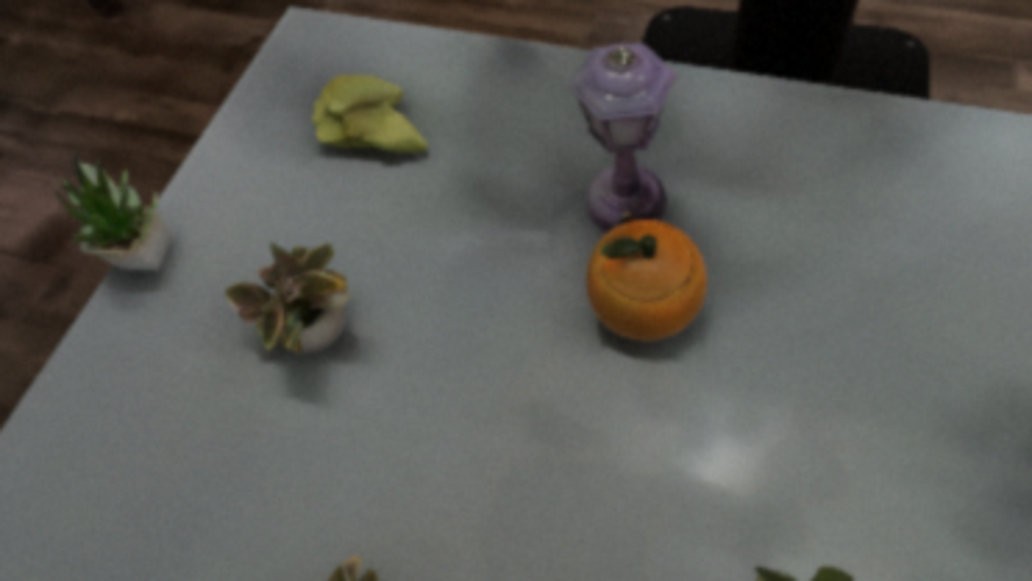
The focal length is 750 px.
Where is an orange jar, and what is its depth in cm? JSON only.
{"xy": [682, 304], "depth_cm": 58.9}
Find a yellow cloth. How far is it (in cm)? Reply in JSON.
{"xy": [354, 123], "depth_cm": 75.3}
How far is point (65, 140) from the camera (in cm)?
184.9
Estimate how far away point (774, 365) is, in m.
0.612
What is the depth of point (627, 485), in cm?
57.0
